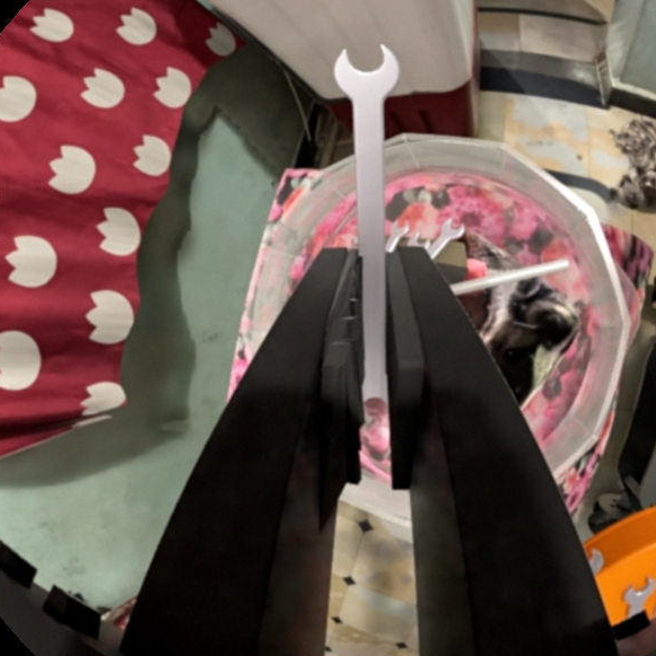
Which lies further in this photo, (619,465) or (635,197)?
(635,197)

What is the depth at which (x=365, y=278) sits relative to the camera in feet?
0.248

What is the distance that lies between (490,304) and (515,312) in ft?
0.061

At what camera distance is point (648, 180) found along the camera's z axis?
1.704ft

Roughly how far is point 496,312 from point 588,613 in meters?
0.211

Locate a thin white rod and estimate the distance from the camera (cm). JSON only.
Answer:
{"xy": [540, 271], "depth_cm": 11.7}

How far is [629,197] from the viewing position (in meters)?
0.563

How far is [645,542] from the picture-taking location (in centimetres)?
5.0

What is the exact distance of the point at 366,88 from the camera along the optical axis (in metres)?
0.053

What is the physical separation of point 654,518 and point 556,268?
11.3 centimetres

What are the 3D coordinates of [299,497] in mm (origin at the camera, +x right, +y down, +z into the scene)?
(-3, 14, 25)

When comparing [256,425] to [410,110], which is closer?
[256,425]

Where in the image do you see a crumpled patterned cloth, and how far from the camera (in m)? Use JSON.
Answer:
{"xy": [635, 190], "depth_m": 0.548}

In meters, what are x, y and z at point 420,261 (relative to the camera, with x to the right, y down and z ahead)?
(0.019, -0.014, 0.063)

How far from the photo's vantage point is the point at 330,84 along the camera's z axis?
2.052ft

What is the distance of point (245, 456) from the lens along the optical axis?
0.024m

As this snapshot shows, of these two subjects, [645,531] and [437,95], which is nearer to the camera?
[645,531]

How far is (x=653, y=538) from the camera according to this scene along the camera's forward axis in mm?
49

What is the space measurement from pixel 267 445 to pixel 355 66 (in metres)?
0.775
